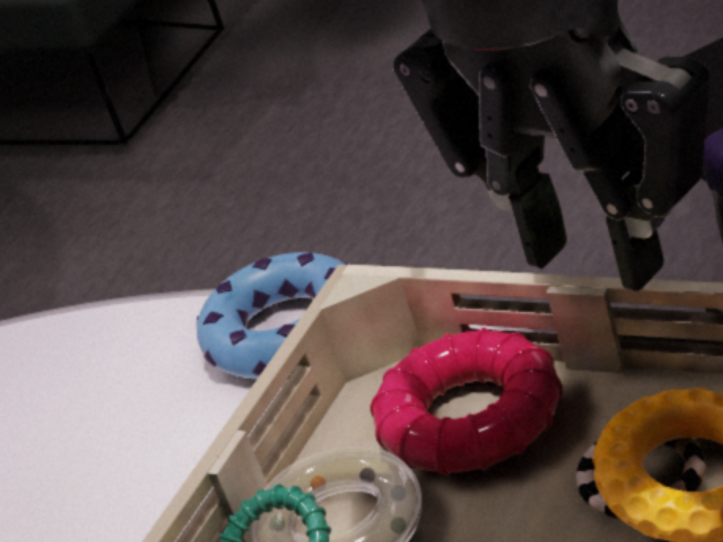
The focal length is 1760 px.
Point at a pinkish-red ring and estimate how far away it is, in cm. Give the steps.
Pixel: (523, 410)
Edges: (378, 441), (554, 361)
Apparent span = sqrt((554 - 378)^2 + (441 - 361)^2) = 193 px
Actual span: about 9.5 cm
Distance from the camera = focal length * actual span / apparent span = 1760 * 9.5 / 193 = 86.6 cm
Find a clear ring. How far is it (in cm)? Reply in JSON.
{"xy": [378, 473], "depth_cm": 83.6}
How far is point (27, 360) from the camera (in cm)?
104.3
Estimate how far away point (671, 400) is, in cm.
80.6
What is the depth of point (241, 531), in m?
0.827
